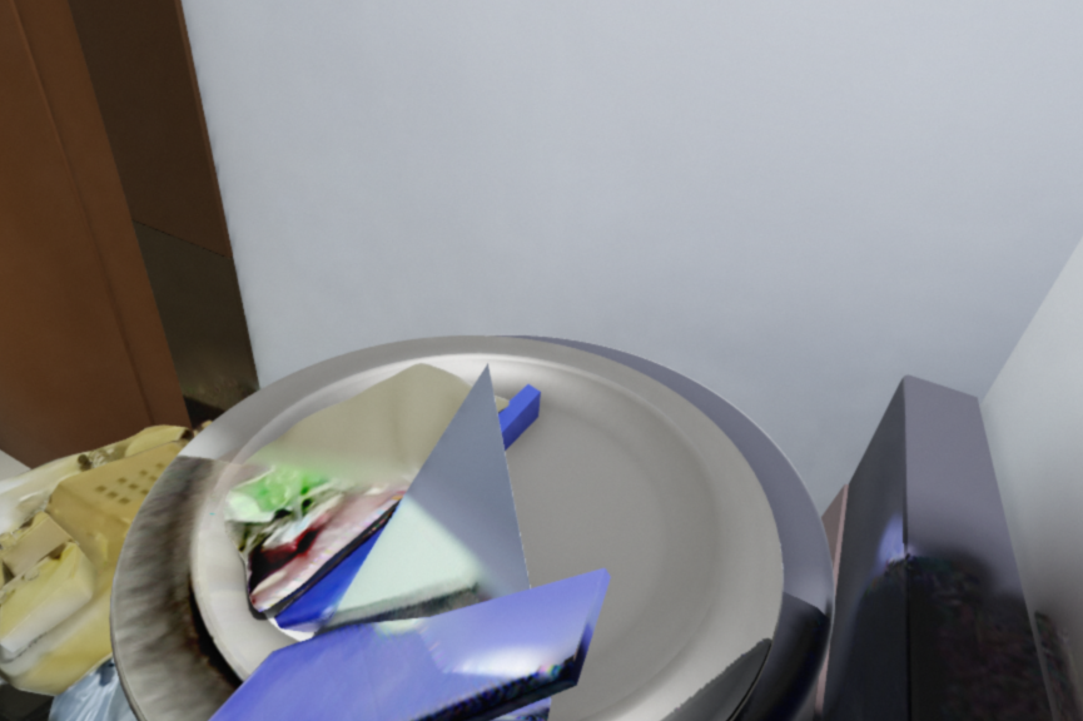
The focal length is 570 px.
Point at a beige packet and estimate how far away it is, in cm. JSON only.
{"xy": [373, 467], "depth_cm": 22.7}
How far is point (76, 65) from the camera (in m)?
0.554
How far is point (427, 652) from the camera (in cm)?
12.4
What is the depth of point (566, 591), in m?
0.122
